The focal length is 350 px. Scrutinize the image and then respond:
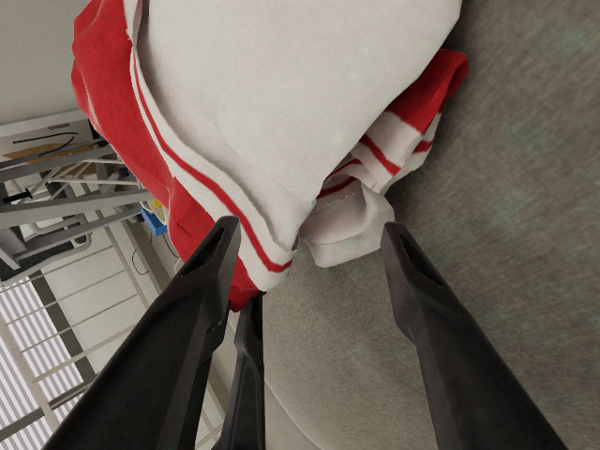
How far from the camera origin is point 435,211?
14.2cm

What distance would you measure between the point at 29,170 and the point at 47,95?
29.07 inches

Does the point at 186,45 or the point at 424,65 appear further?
the point at 186,45

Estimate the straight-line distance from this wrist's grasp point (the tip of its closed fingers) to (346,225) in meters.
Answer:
0.05

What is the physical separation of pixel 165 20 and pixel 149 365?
11.6 cm

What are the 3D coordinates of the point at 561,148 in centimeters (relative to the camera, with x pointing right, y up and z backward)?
(7.4, 2.2, -10.0)

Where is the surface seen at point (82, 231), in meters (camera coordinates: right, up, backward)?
(-1.064, -0.030, -1.722)

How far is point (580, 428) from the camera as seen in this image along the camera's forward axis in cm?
14.7

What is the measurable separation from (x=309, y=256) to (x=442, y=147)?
0.13 metres

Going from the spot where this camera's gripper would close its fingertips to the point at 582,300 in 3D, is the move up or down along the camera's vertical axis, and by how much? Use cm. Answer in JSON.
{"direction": "down", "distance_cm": 2.6}

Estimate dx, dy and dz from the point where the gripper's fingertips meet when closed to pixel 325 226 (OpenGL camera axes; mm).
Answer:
(6, -1, -49)

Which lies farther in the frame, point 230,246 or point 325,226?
point 325,226

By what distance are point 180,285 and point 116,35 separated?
0.12 metres

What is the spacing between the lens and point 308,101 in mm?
100

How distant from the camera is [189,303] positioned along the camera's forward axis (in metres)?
0.07

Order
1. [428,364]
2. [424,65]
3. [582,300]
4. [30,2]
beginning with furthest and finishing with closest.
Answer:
[30,2]
[582,300]
[424,65]
[428,364]

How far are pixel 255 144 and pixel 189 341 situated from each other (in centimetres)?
6.4

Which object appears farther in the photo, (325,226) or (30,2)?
(30,2)

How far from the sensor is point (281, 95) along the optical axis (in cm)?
10.2

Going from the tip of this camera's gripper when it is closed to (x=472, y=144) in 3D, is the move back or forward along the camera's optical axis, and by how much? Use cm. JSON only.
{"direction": "forward", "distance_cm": 2.3}

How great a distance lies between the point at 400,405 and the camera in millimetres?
243

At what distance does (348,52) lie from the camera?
0.10 m

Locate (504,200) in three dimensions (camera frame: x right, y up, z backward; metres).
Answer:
(0.069, 0.008, -0.119)

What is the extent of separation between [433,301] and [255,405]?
10.2cm

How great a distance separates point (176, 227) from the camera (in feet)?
0.49

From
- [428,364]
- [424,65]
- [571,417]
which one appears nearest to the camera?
[428,364]

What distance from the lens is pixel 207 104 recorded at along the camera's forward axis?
4.83 inches
